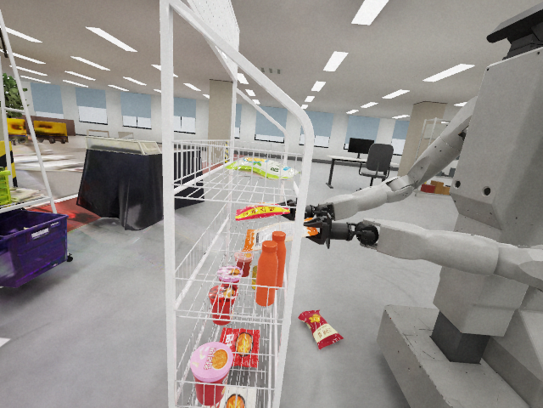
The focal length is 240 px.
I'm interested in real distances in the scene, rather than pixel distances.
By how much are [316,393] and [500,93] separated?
1234 millimetres

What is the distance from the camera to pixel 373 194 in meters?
1.113

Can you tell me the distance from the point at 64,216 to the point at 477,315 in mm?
2094

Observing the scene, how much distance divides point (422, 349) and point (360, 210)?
0.595 meters

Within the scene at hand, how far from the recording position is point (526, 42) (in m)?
0.667

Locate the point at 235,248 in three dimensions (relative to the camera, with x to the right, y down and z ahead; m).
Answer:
(-0.324, 0.400, 2.161)

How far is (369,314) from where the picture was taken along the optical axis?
1.477 meters

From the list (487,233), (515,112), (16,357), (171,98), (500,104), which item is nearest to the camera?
(171,98)

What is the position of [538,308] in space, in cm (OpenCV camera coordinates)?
(95.1, 37.1, 85.8)

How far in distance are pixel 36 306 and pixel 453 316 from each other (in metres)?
1.955

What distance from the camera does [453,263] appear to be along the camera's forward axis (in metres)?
0.642

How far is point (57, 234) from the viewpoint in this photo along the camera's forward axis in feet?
4.731

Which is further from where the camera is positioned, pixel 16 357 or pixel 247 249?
pixel 16 357

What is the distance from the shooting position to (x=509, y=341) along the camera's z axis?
849mm

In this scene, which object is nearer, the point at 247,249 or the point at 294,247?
the point at 294,247

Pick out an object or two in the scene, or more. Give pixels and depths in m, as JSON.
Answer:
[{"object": "noodle cup", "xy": [216, 370], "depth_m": 0.575}, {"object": "orange red container", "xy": [269, 269], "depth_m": 0.546}, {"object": "white wire rack", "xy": [224, 51], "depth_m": 0.377}]

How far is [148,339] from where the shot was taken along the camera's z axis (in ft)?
3.761

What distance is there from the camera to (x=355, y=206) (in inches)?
43.08
